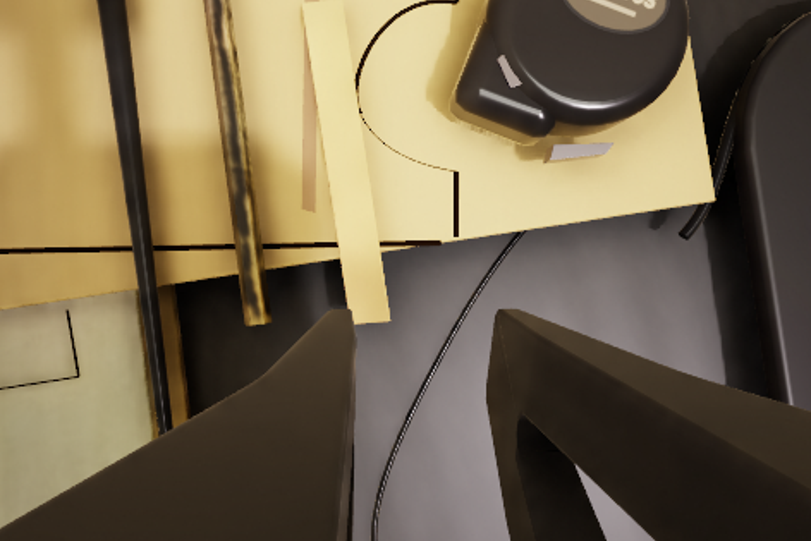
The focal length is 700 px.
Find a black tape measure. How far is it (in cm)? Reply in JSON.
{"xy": [598, 28], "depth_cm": 16.7}
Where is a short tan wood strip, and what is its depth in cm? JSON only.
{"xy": [366, 284], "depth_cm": 18.4}
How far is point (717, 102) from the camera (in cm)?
20.4
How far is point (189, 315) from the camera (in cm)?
20.2
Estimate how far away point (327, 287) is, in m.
0.202
